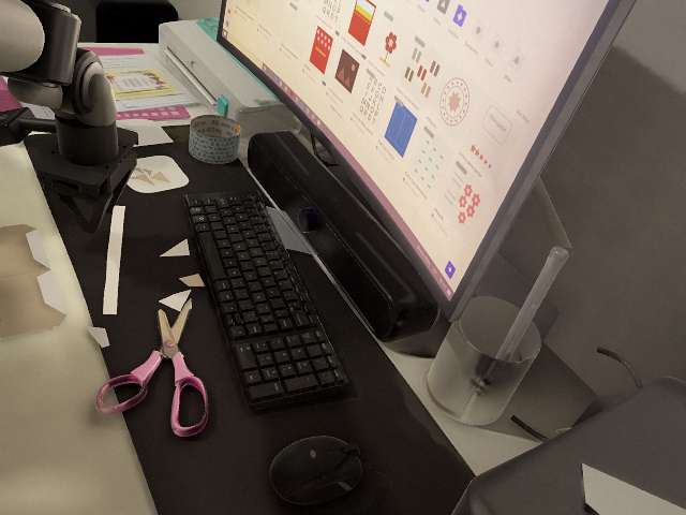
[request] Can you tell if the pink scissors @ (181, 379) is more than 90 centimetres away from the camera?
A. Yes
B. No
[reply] B. No
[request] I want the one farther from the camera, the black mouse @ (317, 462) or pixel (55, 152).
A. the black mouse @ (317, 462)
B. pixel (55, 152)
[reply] B. pixel (55, 152)
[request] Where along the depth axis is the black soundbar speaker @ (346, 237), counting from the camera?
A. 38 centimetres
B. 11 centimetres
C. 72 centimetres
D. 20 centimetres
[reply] C. 72 centimetres
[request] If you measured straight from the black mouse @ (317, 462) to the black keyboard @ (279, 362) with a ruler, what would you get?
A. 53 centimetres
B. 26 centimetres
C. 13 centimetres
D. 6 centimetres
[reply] C. 13 centimetres
